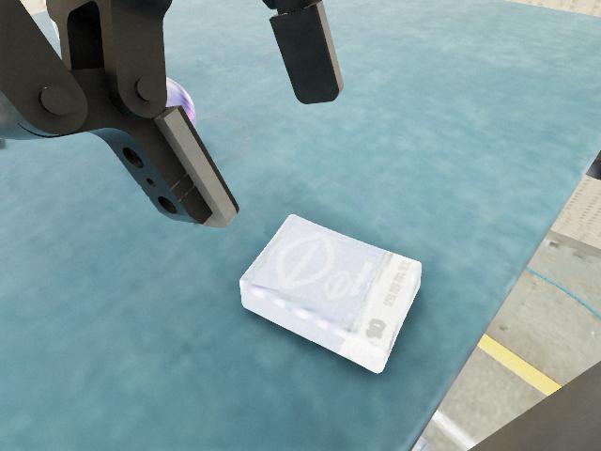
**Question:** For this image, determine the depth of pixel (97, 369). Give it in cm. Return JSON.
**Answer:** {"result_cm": 16.0}

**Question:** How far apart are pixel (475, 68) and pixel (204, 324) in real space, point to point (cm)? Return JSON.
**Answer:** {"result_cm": 33.9}

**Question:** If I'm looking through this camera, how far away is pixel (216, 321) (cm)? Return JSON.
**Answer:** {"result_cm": 17.3}

